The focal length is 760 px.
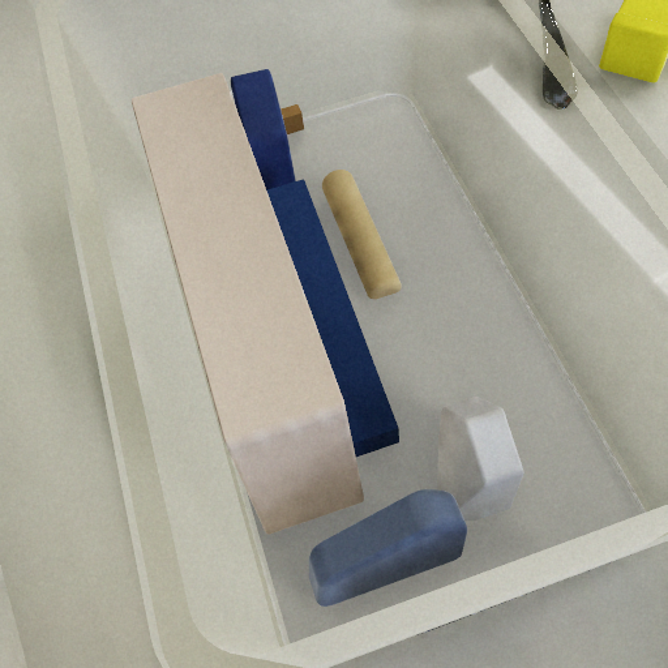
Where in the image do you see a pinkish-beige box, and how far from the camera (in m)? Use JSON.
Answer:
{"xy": [269, 390], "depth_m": 0.276}

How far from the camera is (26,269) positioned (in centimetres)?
41.2

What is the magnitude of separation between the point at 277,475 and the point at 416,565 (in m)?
0.06

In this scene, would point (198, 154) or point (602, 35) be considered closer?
point (198, 154)

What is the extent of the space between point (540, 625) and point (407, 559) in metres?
0.07

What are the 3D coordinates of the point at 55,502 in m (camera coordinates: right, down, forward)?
(-0.126, 0.076, 0.342)

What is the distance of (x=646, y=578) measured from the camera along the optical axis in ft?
1.00

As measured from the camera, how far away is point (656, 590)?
0.30m

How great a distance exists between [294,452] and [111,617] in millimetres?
112

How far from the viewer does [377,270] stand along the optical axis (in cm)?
37.7

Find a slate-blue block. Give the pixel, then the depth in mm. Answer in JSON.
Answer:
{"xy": [339, 562], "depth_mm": 271}

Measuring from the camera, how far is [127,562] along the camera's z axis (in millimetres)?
325

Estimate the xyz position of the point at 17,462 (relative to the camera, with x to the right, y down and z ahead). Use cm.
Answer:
(-14.8, 6.0, 35.4)

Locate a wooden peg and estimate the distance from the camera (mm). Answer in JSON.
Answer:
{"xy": [350, 206], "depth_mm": 396}

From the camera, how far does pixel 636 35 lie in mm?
427

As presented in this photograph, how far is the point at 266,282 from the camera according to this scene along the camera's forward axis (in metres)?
0.30

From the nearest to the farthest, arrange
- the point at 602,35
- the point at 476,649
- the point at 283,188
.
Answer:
1. the point at 476,649
2. the point at 283,188
3. the point at 602,35

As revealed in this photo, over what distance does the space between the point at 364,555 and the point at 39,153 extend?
1.070 feet

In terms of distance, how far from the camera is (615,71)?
45.2cm

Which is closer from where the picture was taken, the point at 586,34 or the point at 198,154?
the point at 198,154
